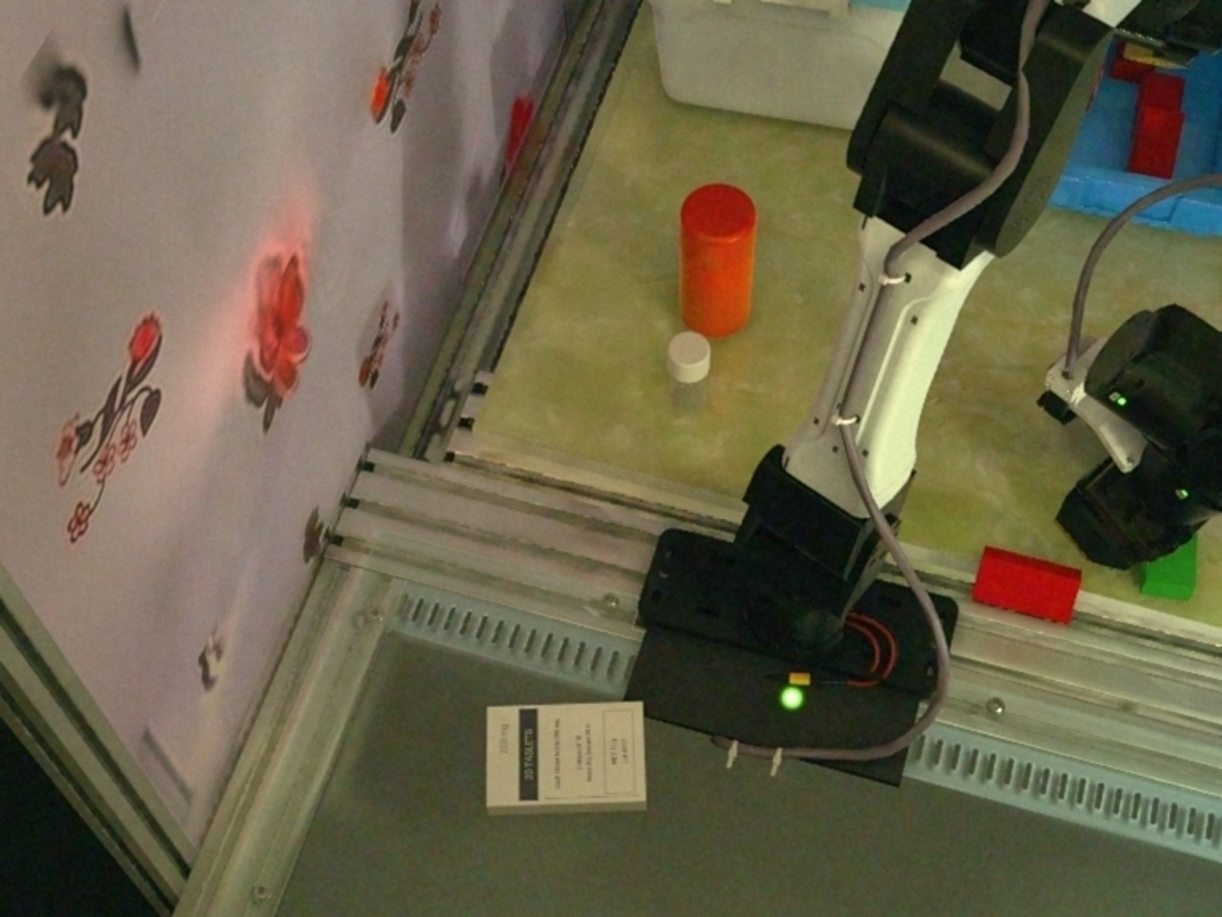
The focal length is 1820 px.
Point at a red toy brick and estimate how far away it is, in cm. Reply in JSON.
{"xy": [1042, 586], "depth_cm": 117.9}
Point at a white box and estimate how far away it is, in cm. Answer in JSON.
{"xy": [557, 771], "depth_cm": 112.0}
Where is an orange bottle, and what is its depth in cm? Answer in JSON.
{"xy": [716, 292], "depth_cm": 125.2}
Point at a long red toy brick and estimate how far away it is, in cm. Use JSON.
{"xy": [1162, 148], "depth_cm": 133.4}
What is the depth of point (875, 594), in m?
1.178
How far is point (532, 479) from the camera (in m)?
1.280
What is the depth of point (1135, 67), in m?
1.400
